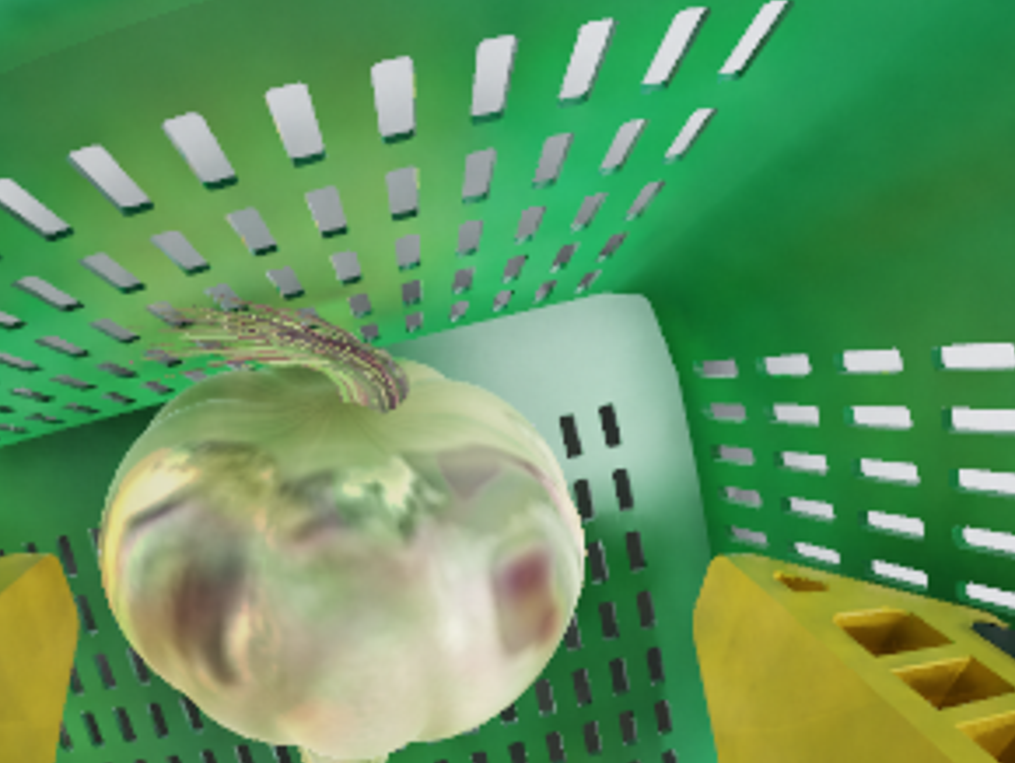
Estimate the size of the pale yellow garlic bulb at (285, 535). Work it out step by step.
True size ≈ 5.4 cm
Endpoints: (122, 464), (552, 652)
Size in pixels = √((552 − 122)² + (652 − 464)²) = 469 px
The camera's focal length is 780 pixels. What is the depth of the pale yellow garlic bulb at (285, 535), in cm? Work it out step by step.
Distance = focal length × true size / size in pixels = 780 × 5.4 / 469 = 9.0 cm
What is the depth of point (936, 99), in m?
0.062
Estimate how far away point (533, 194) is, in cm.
7.8
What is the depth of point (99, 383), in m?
0.110
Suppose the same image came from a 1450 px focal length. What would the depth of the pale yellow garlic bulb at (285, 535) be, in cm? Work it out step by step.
Distance = focal length × true size / size in pixels = 1450 × 5.4 / 469 = 16.7 cm
